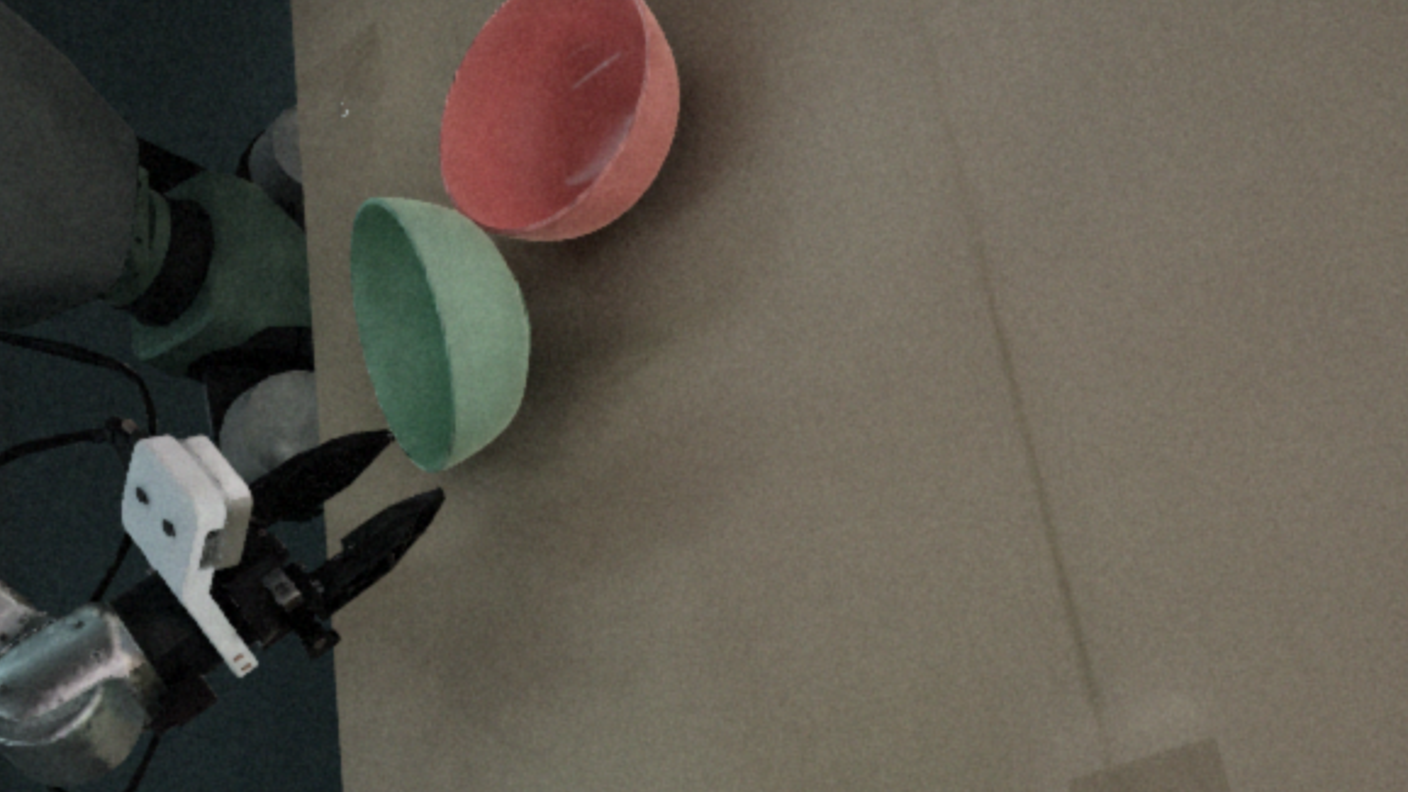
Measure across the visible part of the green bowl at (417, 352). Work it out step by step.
True span ≈ 11.8 cm
Opposite edges: (412, 200), (474, 450)
Apparent span = √((474 - 412)² + (450 - 200)²) = 258 px
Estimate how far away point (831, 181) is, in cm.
65.1
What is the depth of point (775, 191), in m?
0.67
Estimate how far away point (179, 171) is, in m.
1.74
